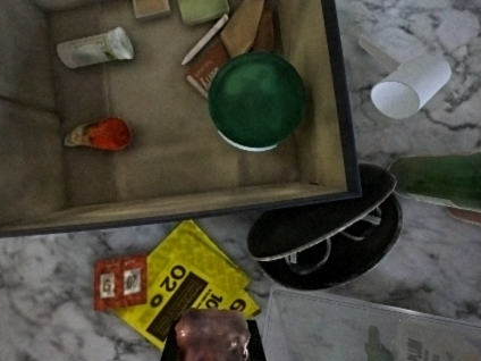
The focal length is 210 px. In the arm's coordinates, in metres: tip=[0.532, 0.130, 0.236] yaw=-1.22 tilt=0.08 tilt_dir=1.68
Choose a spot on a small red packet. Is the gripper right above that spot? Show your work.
Small red packet: pixel (114, 291)
Where the gripper would land: (225, 236)
Offset right in the picture ≈ -0.141 m
Offset up in the picture ≈ -0.069 m
Picture right, in the arm's axes = (cos(yaw), sin(yaw)) = (cos(-1.22), sin(-1.22)) = (0.344, -0.939)
Picture up, in the arm's axes = (-sin(yaw), cos(yaw)) = (0.939, 0.344)
Move = offset right × picture right + offset up × picture up = -0.141 × (0.344, -0.939) + (-0.069) × (0.939, 0.344) = (-0.113, 0.109) m
Target = tip + move = (0.532, 0.130) + (-0.113, 0.109) = (0.419, 0.239) m
Distance to move = √((-0.113)² + 0.109²) = 0.157 m
Lined up (within 0.02 m)? 0.157 ≥ 0.02, so no
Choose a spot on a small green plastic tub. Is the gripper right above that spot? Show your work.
Small green plastic tub: pixel (260, 98)
Where the gripper would land: (225, 236)
Offset right in the picture ≈ 0.035 m
Offset up in the picture ≈ 0.152 m
Picture right, in the arm's axes = (cos(yaw), sin(yaw)) = (cos(-1.22), sin(-1.22)) = (0.344, -0.939)
Picture up, in the arm's axes = (-sin(yaw), cos(yaw)) = (0.939, 0.344)
Move = offset right × picture right + offset up × picture up = 0.035 × (0.344, -0.939) + 0.152 × (0.939, 0.344) = (0.155, 0.019) m
Target = tip + move = (0.532, 0.130) + (0.155, 0.019) = (0.687, 0.149) m
Distance to move = √(0.155² + 0.019²) = 0.156 m
Lined up (within 0.02 m)? 0.156 ≥ 0.02, so no
